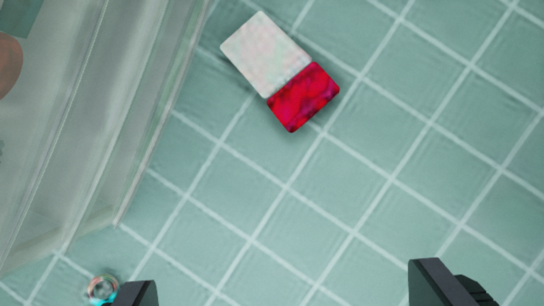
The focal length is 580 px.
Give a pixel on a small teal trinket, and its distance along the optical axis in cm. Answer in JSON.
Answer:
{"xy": [96, 301], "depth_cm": 35.1}

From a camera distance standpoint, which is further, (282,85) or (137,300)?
(282,85)

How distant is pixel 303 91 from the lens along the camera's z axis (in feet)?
1.07

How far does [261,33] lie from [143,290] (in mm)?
217

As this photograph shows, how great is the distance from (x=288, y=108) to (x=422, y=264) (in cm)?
19.7

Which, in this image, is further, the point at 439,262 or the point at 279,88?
the point at 279,88

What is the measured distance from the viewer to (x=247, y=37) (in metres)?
0.33

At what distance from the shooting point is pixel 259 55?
32.8 cm

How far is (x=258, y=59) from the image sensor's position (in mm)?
328

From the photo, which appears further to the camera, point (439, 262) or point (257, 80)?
point (257, 80)

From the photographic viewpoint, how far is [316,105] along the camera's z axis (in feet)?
1.07

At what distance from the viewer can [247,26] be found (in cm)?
32.8

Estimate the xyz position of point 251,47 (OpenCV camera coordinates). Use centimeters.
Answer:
(-1.2, -6.0, 32.8)

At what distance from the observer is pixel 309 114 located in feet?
1.07

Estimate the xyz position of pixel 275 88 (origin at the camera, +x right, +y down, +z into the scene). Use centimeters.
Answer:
(0.2, -3.6, 32.8)

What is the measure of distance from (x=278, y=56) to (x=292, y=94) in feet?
0.08

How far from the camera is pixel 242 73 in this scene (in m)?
0.33

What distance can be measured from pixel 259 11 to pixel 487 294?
0.23 meters
